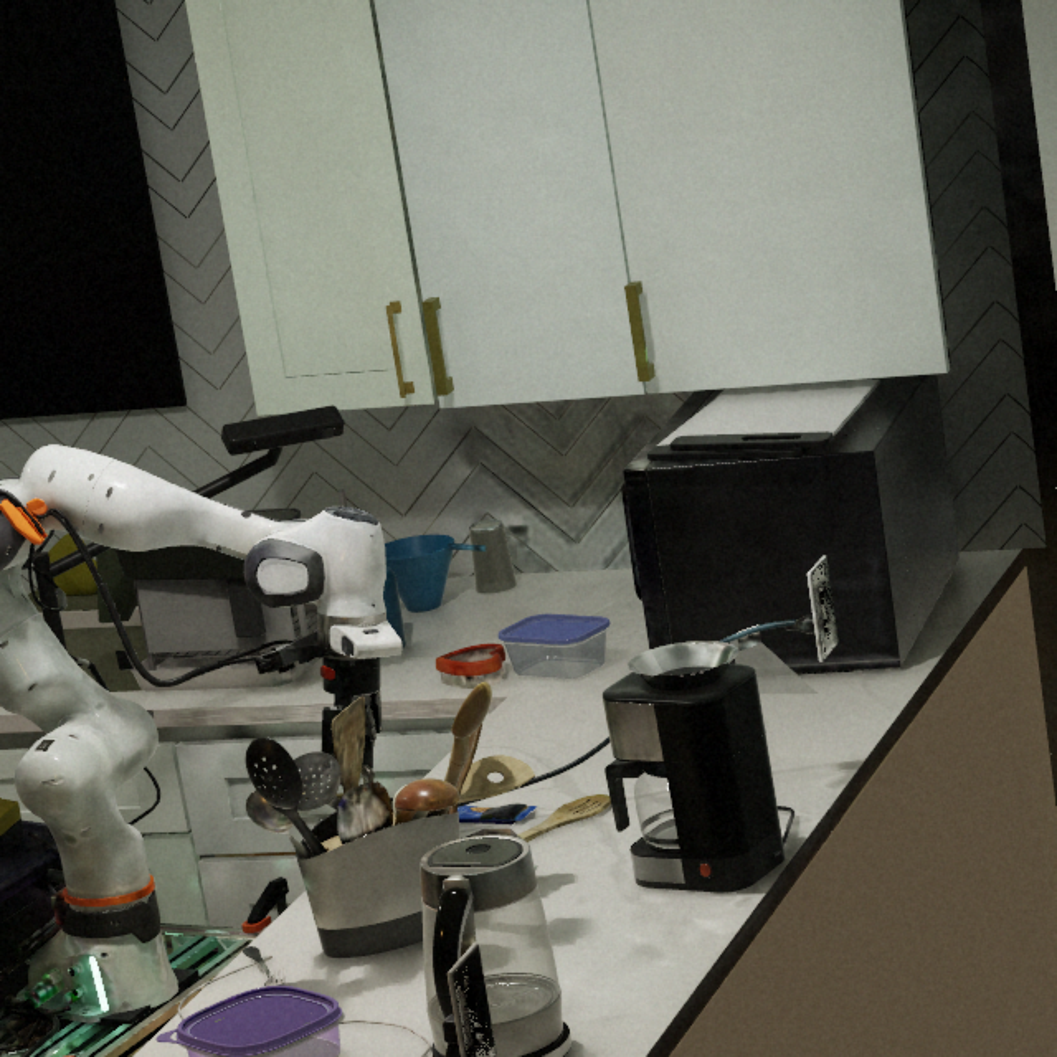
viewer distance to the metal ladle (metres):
4.47
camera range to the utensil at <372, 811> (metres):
4.52
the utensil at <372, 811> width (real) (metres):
0.07
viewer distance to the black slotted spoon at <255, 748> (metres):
4.41
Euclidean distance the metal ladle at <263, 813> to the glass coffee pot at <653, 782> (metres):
0.49
